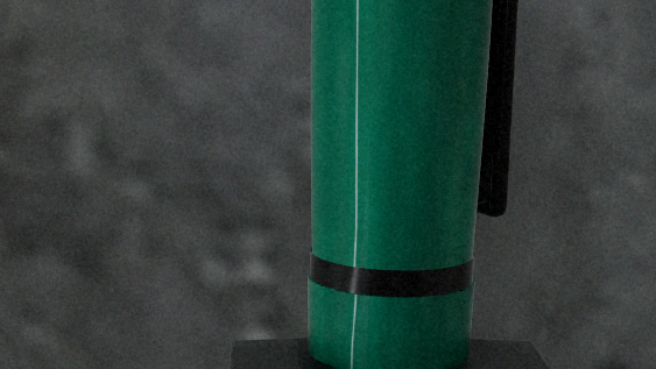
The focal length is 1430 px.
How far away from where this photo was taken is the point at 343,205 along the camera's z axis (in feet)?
0.308

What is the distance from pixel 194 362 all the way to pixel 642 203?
0.052 metres

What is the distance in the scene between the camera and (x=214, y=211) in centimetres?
15.6

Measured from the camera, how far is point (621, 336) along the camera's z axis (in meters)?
0.161

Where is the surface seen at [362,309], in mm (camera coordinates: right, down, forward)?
(2, 8, 94)

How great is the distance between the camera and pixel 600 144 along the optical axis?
0.515 ft

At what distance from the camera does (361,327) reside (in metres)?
0.094

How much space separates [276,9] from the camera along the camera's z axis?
6.01 inches

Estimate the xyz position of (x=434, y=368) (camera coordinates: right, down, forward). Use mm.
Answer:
(7, 12, 95)

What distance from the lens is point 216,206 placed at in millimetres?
156

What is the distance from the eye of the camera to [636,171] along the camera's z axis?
6.21 inches

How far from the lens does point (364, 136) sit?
0.303 ft

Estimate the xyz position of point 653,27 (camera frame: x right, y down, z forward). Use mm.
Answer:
(34, -17, 155)
